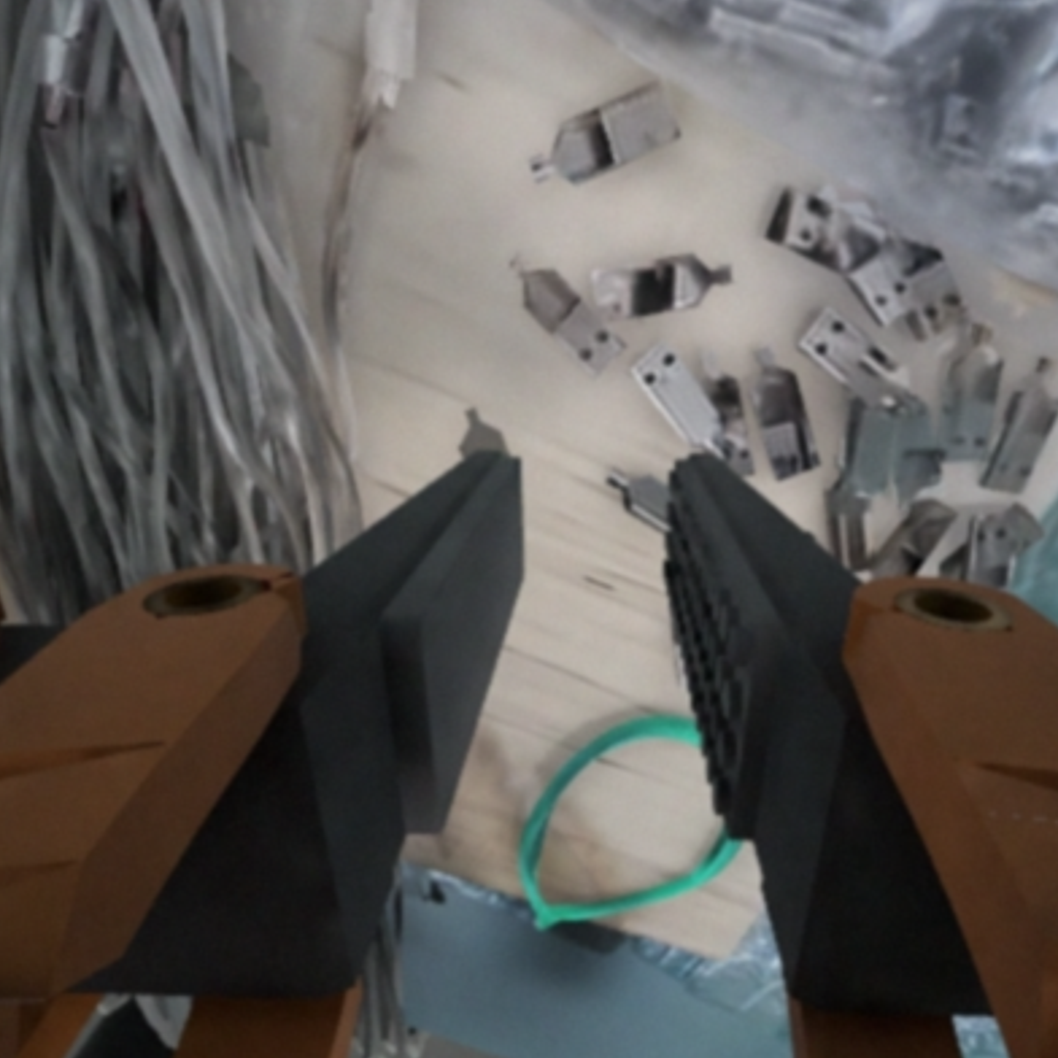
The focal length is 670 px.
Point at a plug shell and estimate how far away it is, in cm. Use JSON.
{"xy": [905, 246], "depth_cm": 16.0}
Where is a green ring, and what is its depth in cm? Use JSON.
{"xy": [716, 854], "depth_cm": 24.0}
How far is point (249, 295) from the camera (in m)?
0.158
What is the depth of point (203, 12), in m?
0.129
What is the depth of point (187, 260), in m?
0.158
